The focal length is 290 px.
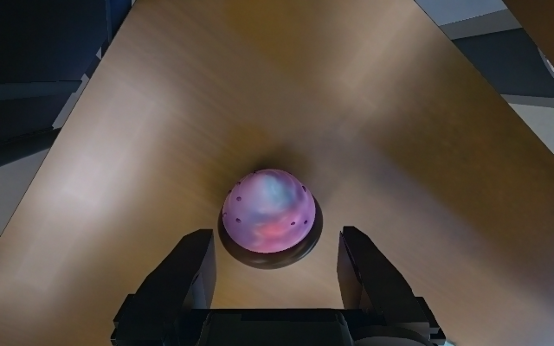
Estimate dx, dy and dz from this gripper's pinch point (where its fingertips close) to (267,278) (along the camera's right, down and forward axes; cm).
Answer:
(-0.6, 3.4, 5.2)

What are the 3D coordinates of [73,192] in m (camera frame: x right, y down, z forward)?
(-0.106, 0.010, 0.148)

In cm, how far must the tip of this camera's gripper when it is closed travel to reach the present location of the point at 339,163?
6.1

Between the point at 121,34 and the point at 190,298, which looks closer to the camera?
the point at 190,298

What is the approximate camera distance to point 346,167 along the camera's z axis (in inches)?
6.35

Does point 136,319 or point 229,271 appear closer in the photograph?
point 136,319

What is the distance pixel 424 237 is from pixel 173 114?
16.7 cm

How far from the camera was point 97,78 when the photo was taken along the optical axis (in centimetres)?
13.3

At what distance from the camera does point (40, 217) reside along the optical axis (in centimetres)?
15.1

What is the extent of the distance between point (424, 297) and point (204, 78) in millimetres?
202

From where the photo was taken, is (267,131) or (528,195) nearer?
(267,131)

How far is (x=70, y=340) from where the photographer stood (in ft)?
0.584

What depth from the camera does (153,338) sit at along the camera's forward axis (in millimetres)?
77

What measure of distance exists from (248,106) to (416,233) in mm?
131

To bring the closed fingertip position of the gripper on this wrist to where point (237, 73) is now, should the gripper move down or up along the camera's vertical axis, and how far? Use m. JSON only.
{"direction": "up", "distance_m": 0.081}

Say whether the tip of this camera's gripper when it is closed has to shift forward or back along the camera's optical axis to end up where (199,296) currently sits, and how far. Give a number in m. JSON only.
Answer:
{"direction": "back", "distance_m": 0.030}

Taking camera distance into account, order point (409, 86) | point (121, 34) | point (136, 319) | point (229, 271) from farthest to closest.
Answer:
point (229, 271) → point (409, 86) → point (121, 34) → point (136, 319)

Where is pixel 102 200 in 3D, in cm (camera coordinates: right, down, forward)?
(-9.3, 1.4, 15.2)

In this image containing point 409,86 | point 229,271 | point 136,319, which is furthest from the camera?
point 229,271

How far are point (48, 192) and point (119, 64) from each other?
0.077 metres

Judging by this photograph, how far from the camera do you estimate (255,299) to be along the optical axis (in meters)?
0.184

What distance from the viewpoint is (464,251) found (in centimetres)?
19.1

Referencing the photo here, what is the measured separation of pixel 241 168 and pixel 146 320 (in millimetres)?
89

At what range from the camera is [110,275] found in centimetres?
16.7

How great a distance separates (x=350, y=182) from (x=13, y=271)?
0.195m

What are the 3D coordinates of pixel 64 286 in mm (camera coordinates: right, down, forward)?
(-123, 66, 166)

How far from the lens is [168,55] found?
0.133 m
